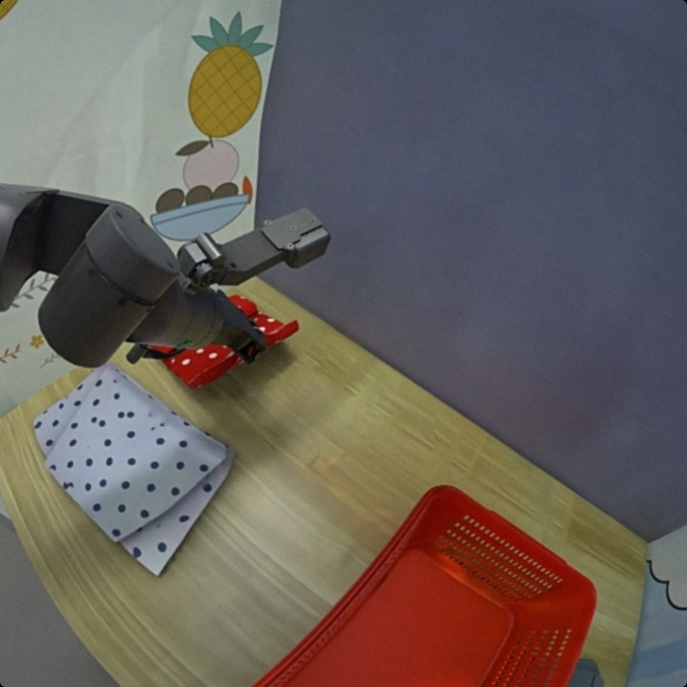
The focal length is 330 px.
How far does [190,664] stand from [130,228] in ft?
1.251

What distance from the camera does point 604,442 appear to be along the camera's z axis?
379 mm

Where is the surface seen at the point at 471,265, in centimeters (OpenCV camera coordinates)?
(16.7, -10.2, 40.5)

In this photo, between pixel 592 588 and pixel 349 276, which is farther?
pixel 349 276

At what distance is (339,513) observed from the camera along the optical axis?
1.191ft

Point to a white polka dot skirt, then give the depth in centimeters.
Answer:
(143, 467), 31.9 centimeters

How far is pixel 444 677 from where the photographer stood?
221mm

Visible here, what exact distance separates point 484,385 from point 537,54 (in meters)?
0.457

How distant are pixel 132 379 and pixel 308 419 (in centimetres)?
26.3

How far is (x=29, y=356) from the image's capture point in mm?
343

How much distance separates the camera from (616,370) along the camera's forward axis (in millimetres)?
333

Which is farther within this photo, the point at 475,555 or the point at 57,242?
the point at 475,555

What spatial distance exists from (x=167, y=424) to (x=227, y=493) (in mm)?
115

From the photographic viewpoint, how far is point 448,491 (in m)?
0.298

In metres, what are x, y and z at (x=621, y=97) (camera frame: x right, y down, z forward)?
(0.293, -0.259, 0.193)

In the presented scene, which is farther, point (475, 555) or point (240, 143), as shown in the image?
point (240, 143)

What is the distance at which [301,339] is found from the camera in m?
0.567

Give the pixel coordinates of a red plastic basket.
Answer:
(412, 615)

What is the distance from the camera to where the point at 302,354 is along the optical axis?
542mm
